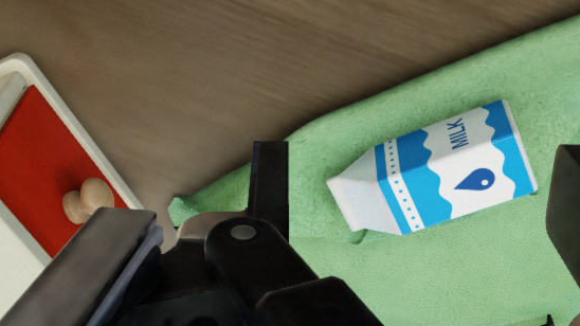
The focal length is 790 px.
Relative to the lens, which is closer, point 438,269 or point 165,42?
point 165,42

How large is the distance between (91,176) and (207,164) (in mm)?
67

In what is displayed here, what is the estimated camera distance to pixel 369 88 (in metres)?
0.433

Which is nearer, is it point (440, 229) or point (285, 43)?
point (285, 43)

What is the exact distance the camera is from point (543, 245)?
0.488 metres

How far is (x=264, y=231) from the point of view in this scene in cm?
12.4

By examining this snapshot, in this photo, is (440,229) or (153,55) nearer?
(153,55)

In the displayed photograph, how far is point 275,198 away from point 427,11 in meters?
0.289

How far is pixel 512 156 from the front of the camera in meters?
0.400

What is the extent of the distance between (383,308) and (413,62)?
0.181 metres

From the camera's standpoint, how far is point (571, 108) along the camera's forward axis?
432 millimetres

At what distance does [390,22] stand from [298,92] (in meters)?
0.063

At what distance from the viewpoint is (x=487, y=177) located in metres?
0.407

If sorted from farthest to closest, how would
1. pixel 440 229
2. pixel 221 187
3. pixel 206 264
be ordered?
pixel 440 229
pixel 221 187
pixel 206 264

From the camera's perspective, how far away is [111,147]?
18.14 inches

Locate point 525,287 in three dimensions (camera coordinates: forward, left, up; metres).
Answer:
(0.509, -0.152, -0.080)

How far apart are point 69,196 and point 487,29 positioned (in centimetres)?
23.5

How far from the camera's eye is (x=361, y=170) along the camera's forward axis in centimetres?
42.9

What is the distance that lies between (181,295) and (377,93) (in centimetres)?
32.7

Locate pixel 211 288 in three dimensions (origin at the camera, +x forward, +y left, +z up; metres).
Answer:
(0.121, 0.012, -0.019)

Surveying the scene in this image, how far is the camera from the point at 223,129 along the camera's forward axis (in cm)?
45.1

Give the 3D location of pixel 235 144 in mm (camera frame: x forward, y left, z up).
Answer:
(457, 32, 11)

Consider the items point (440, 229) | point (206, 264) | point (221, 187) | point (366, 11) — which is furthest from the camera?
point (440, 229)
